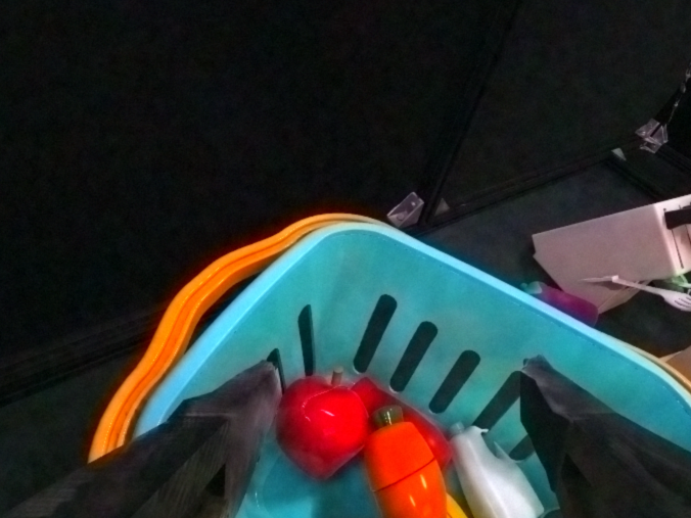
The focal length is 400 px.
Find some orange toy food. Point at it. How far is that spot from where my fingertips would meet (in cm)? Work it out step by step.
Where the fingertips would meet: pixel (394, 391), depth ≈ 10.6 cm
Orange toy food: pixel (399, 465), depth ≈ 21.5 cm
Ahead = object depth − fingertip depth = 21.5 − 10.6 = 10.9 cm
Right of the fingertips ≈ 0.2 cm
Down from the fingertips ≈ 7.9 cm
Straight-line distance = √(ahead² + right² + down²) = √(10.9² + 0.2² + 7.9²) = 13.5 cm
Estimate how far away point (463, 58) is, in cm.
31.1
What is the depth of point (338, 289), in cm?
25.5
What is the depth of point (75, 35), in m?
0.160
